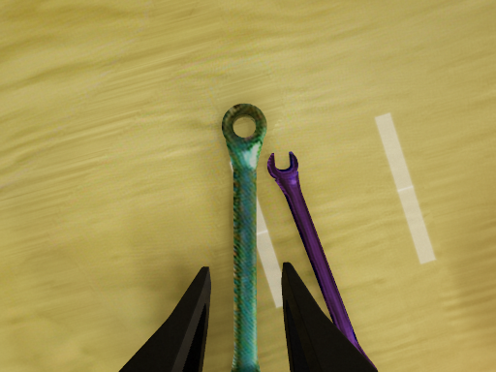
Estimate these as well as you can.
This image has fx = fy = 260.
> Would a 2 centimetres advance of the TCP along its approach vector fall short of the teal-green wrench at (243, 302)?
Nope
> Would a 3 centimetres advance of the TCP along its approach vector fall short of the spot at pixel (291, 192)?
Yep
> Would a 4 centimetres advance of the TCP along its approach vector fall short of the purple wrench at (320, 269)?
Nope
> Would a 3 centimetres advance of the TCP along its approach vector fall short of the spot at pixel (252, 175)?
Yep
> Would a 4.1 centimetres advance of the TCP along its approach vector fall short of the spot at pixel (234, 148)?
Yep
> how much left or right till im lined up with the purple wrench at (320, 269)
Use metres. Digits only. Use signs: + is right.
0.042
